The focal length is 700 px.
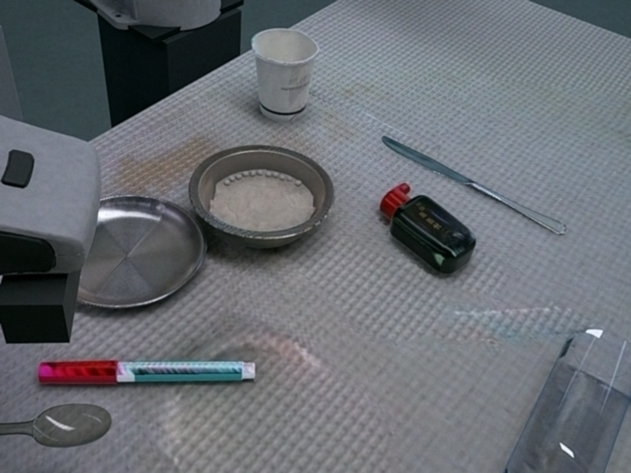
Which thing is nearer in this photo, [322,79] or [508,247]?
[508,247]

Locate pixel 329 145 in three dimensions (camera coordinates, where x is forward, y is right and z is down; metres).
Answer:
(0.769, 0.015, -0.101)

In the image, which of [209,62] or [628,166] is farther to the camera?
[209,62]

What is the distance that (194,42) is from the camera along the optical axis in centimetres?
93.5

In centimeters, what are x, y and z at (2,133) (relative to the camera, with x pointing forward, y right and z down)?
(29.0, -13.0, -4.3)

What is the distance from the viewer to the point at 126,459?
1.594ft

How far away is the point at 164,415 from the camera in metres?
0.513

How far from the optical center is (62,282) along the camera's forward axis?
0.281 meters

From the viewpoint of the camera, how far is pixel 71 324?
0.962 feet

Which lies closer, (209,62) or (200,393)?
(200,393)

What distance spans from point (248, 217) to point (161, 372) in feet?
0.596

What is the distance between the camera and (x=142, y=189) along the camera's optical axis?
27.05 inches

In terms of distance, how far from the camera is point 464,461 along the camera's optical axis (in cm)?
51.1

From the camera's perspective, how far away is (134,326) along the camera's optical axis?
0.568 metres

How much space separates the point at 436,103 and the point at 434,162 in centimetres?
12.3

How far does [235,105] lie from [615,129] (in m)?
0.462

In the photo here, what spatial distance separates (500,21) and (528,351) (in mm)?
611
